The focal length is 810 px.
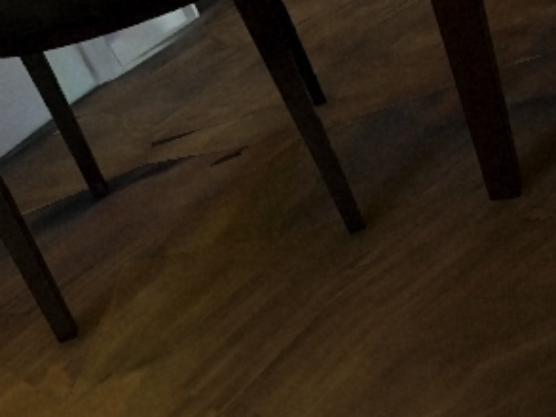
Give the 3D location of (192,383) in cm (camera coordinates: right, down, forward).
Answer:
(-9.9, 20.5, 96.7)

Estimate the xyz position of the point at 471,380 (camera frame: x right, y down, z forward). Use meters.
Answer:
(0.193, 0.171, 0.800)

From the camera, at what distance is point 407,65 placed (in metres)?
1.430

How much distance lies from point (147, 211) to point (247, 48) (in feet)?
1.949

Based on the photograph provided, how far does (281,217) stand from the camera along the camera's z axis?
1.185 m

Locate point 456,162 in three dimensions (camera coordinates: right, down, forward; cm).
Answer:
(25.0, -6.6, 112.1)

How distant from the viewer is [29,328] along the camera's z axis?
1210mm

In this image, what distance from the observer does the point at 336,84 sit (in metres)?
1.479

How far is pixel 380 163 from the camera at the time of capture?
1.196m

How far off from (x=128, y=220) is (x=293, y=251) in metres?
0.374

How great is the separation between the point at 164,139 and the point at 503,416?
38.93 inches

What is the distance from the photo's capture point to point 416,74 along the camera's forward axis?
4.545 ft

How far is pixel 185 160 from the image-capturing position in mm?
1467

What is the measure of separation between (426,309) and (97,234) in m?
0.657

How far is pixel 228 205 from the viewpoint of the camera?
1.273 m

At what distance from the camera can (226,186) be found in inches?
52.18
